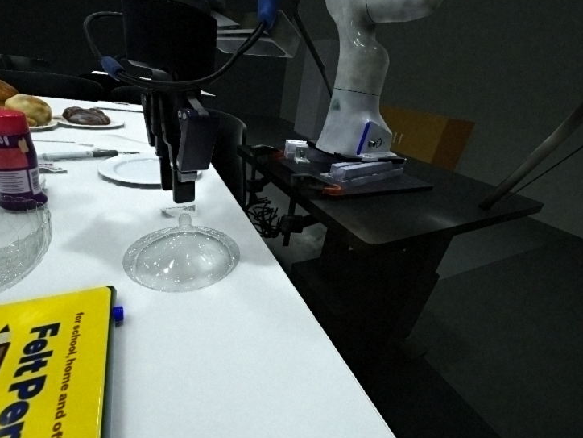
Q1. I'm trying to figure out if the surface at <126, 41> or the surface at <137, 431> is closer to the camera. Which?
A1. the surface at <137, 431>

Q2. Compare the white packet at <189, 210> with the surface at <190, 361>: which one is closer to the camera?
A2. the surface at <190, 361>

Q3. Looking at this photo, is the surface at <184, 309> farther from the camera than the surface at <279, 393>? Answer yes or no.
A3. yes

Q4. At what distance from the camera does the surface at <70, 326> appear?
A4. approximately 0.192 meters

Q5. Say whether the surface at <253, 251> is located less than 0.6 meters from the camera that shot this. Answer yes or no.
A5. yes

